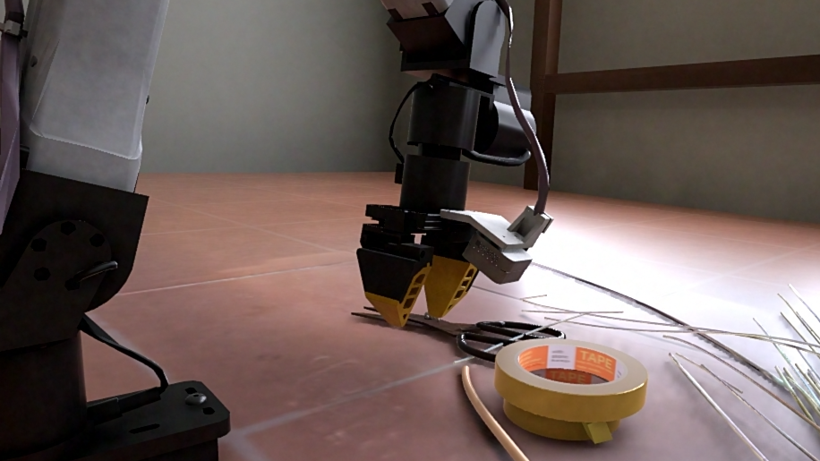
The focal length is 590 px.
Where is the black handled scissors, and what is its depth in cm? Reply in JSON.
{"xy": [431, 321], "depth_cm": 60.9}
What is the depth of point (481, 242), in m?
0.46
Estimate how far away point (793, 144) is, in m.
1.70
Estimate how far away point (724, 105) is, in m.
1.84
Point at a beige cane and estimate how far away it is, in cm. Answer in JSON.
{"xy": [470, 391], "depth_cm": 43.6}
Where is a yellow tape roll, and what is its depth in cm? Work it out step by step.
Location: (627, 394)
Edge pixels: (494, 371), (646, 389)
Span in pixels = sqrt((646 - 494)^2 + (389 - 371)^2) = 153 px
Real span ≈ 10.2 cm
Depth = focal length * real span / span in pixels = 590 * 10.2 / 153 = 39.3 cm
